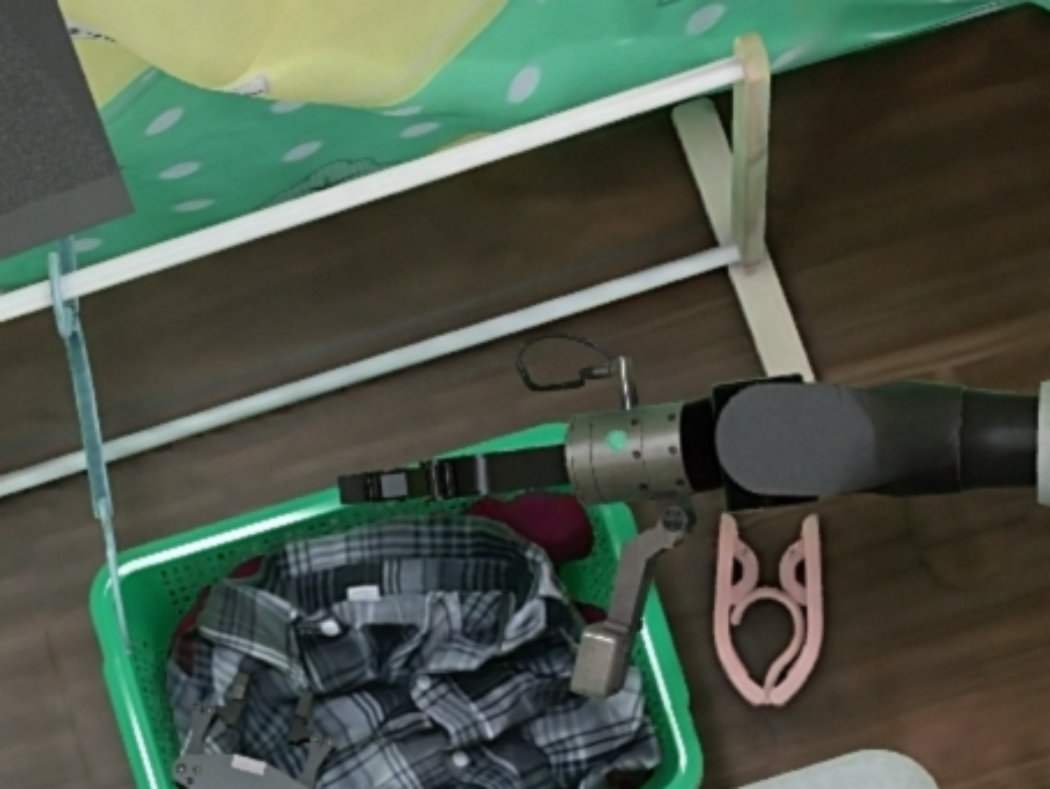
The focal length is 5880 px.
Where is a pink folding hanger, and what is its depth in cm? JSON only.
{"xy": [792, 598], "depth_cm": 392.5}
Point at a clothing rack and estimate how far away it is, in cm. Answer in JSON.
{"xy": [745, 257], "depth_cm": 392.3}
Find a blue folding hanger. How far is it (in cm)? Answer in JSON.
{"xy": [68, 264], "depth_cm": 359.1}
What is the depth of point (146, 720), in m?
3.796
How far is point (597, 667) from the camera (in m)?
3.609
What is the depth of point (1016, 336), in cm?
396.5
